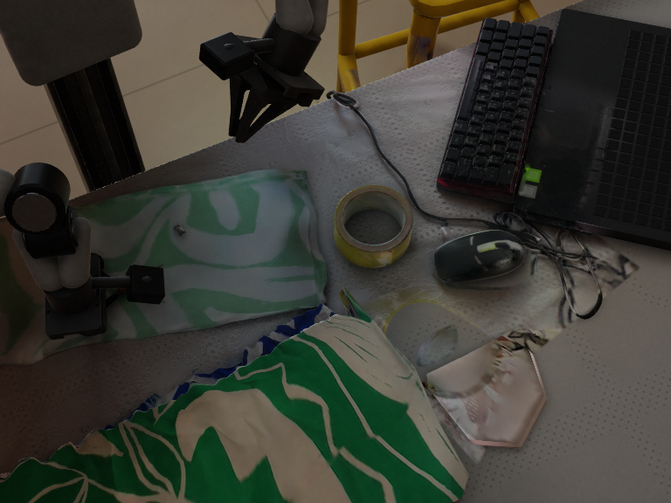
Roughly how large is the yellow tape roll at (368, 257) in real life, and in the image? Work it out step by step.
Physical span ≈ 11.0 cm
Opposite edges: (371, 268), (375, 185)
Span in the image = √((375 − 371)² + (268 − 185)²) = 83 px
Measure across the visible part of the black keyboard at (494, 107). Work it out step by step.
Physical span ≈ 10.5 cm
Opposite edges: (459, 99), (532, 117)
Span in the image = √((532 − 459)² + (117 − 99)²) = 75 px
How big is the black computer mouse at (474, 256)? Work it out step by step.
Physical span ≈ 11.7 cm
Opposite edges: (435, 264), (522, 247)
Span in the image = √((522 − 435)² + (264 − 247)²) = 89 px
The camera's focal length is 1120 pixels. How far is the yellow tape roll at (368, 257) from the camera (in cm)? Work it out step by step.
Distance from the camera = focal length × physical span / span in the image = 1120 × 11.0 / 83 = 148.4 cm
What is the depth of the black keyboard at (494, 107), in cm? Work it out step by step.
Distance from the camera = focal length × physical span / span in the image = 1120 × 10.5 / 75 = 156.8 cm
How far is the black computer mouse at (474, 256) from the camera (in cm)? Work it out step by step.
Distance from the camera = focal length × physical span / span in the image = 1120 × 11.7 / 89 = 147.2 cm
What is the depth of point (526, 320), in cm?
141.3
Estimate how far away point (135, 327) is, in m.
1.423
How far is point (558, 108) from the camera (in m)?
1.552
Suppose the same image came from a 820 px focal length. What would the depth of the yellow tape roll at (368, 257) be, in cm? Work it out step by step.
Distance from the camera = focal length × physical span / span in the image = 820 × 11.0 / 83 = 108.7 cm
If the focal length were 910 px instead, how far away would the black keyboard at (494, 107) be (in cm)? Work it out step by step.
Distance from the camera = focal length × physical span / span in the image = 910 × 10.5 / 75 = 127.4 cm
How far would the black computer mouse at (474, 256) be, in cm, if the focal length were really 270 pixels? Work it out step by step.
Distance from the camera = focal length × physical span / span in the image = 270 × 11.7 / 89 = 35.5 cm
